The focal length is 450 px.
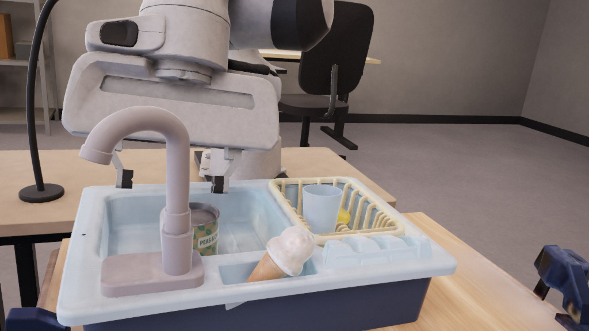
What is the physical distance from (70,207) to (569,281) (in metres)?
0.74

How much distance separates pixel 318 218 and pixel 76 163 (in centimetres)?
66.3

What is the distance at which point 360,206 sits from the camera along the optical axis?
2.023ft

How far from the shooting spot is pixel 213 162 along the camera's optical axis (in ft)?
2.94

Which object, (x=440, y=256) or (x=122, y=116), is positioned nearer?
(x=122, y=116)

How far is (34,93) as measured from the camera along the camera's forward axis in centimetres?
73.5

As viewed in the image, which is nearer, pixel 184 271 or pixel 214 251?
pixel 184 271

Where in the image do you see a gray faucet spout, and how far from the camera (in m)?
(179,199), 0.371 m

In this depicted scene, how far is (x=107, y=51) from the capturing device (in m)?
0.40

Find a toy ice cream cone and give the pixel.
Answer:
[270, 267]

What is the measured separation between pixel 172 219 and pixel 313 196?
190 mm

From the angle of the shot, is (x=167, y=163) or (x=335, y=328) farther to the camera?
(x=335, y=328)

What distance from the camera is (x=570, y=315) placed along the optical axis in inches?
20.30

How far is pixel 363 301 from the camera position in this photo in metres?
0.47

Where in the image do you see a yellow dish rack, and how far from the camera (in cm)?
(273, 186), 61.7 cm

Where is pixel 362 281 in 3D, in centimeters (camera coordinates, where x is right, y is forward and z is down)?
(6.8, 44.4, 11.6)

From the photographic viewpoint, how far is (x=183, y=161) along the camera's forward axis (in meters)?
0.36

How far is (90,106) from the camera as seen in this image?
0.40 meters

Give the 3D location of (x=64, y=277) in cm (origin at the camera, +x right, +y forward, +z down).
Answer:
(-20.3, 39.3, 9.8)

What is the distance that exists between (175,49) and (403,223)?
1.124 feet
